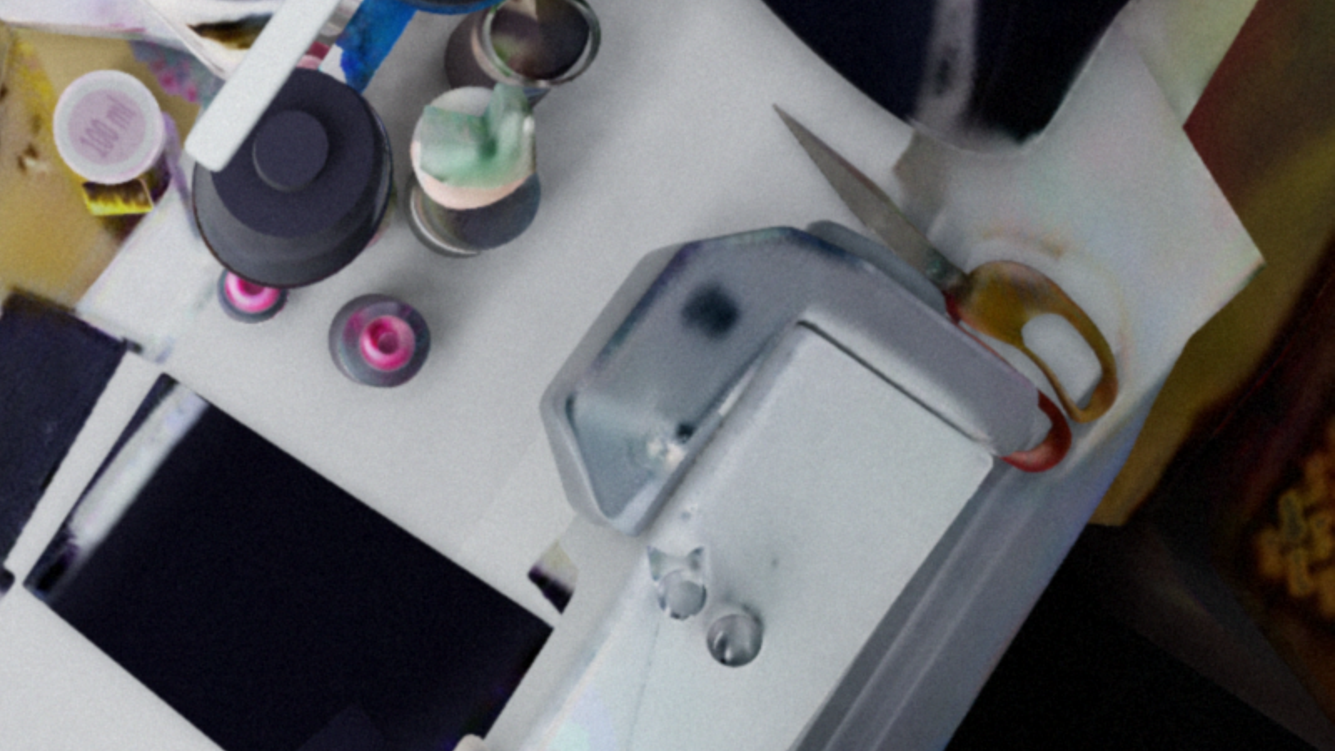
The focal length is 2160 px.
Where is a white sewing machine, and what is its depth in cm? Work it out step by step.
Pixel: (800, 404)
Edges: (542, 428), (851, 660)
Apparent span = sqrt((851 - 542)**2 + (660 - 428)**2) = 386 px
True span ~ 19.4 cm
Depth = focal length * true span / apparent span = 2160 * 19.4 / 386 = 108.6 cm
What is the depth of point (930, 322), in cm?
102.6
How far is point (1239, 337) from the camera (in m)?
1.552
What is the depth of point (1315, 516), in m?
1.491
